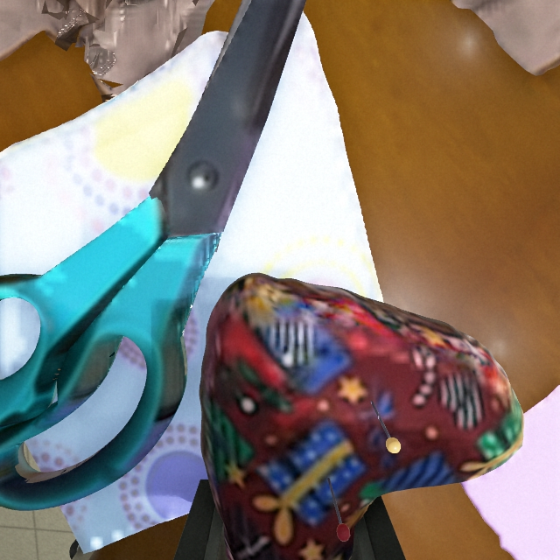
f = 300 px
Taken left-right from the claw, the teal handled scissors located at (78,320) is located 64mm to the left.
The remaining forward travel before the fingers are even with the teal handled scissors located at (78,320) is 10mm.
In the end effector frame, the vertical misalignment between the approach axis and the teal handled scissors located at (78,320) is 64mm up.
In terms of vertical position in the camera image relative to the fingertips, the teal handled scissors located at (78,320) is further up.
